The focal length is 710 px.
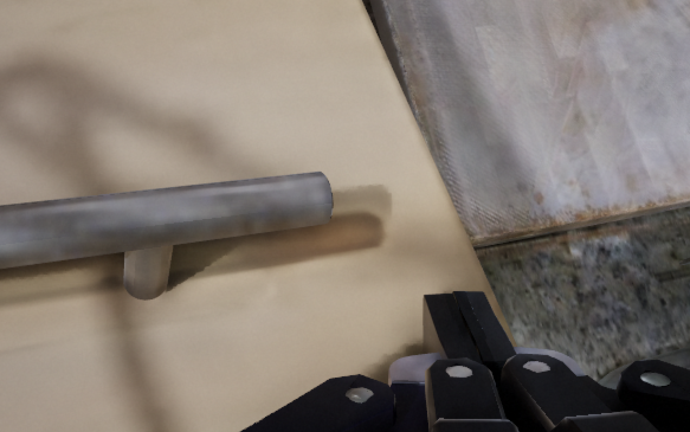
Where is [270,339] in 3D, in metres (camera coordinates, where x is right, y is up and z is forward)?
(-0.017, -0.029, 0.164)

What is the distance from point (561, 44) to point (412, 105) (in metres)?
0.174

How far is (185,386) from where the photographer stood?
0.153 metres

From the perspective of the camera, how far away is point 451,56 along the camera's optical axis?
0.661 m

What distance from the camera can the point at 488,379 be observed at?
12.0 cm

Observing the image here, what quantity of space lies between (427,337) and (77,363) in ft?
0.249

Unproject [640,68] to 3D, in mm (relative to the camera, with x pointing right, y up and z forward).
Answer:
(295, 147, 707)

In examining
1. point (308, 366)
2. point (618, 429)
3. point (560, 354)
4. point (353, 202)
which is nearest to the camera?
point (618, 429)

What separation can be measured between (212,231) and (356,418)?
0.052m

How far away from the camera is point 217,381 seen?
156 mm

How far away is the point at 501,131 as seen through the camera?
0.647 metres

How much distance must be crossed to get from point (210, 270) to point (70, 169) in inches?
1.68

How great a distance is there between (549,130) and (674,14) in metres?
0.216

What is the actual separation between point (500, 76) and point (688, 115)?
0.655 feet

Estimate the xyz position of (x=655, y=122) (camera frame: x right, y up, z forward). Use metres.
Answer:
(0.301, 0.091, 0.690)

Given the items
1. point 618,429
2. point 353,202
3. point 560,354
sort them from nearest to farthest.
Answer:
point 618,429 → point 560,354 → point 353,202

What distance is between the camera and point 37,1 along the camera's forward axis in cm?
19.9

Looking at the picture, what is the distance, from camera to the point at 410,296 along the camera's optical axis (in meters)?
0.181

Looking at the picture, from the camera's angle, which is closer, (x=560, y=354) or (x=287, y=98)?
(x=560, y=354)

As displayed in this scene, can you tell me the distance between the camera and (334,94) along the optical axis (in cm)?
21.2

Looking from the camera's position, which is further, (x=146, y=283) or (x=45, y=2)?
(x=45, y=2)

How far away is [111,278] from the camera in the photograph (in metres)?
0.162

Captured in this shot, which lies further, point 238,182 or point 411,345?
point 411,345
